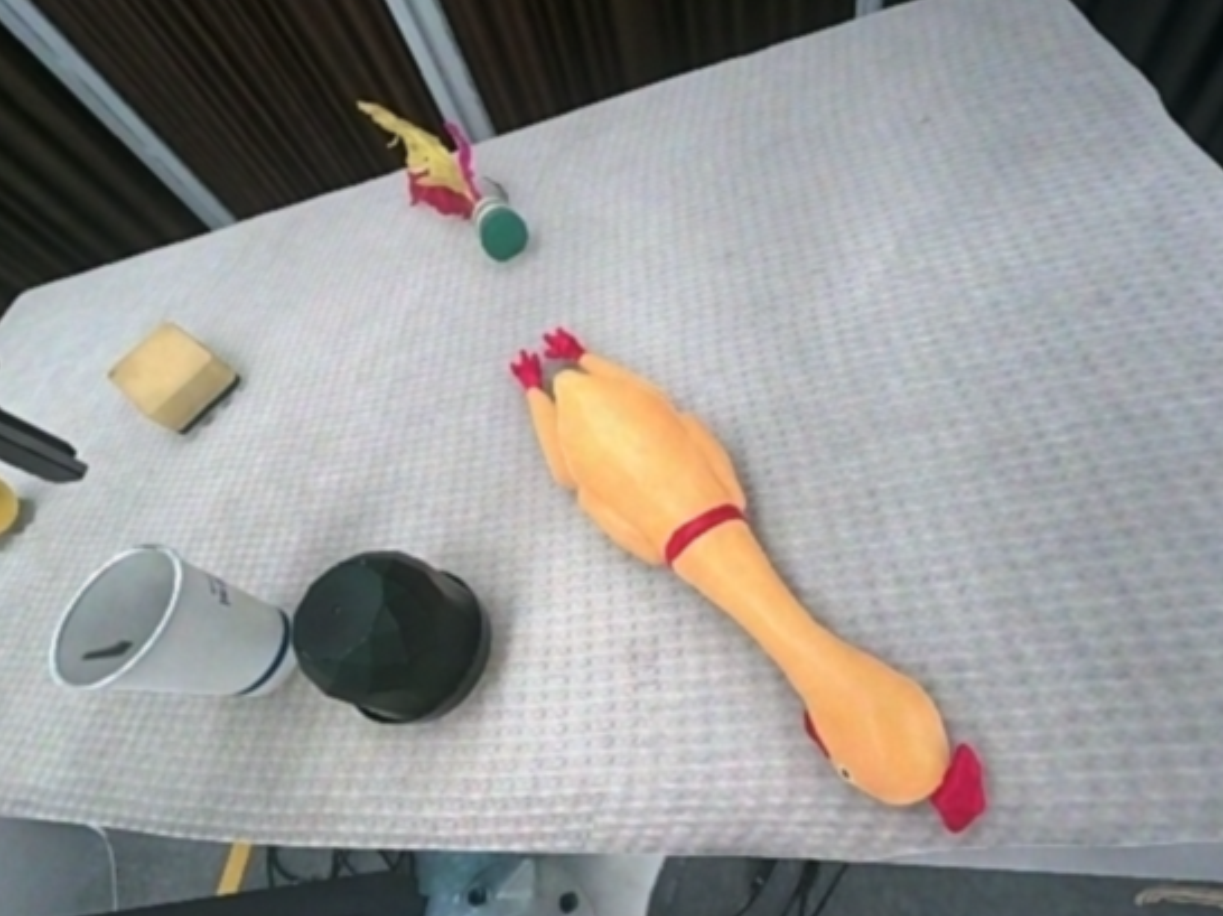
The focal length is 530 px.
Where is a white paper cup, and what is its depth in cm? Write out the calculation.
Location: (133, 617)
Opposite edges: (172, 691), (176, 551)
Apparent size = √((176 − 172)² + (691 − 551)²) = 140 px
Real size ≈ 7.0 cm
Distance from the camera = focal length × real size ÷ apparent size = 530 × 7.0 ÷ 140 = 26.5 cm
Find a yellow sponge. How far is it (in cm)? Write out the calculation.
Location: (178, 379)
Opposite edges: (139, 410), (205, 347)
Apparent size = √((205 − 139)² + (410 − 347)²) = 91 px
Real size ≈ 7.3 cm
Distance from the camera = focal length × real size ÷ apparent size = 530 × 7.3 ÷ 91 = 42.5 cm
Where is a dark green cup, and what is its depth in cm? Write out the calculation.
Location: (363, 637)
Opposite edges: (305, 593), (465, 674)
Apparent size = √((465 − 305)² + (674 − 593)²) = 179 px
Real size ≈ 8.2 cm
Distance from the camera = focal length × real size ÷ apparent size = 530 × 8.2 ÷ 179 = 24.3 cm
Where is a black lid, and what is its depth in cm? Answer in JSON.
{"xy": [467, 686], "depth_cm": 26.7}
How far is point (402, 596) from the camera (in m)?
0.235
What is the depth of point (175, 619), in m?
0.247
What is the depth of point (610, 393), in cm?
26.2
